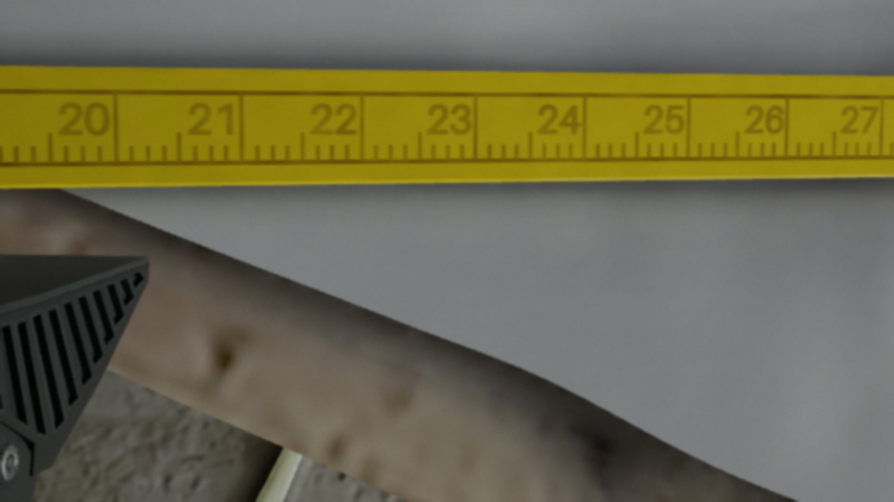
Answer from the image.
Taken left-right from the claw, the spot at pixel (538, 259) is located 8 cm right.
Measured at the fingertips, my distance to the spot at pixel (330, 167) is 6 cm.
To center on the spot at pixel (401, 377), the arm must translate right.
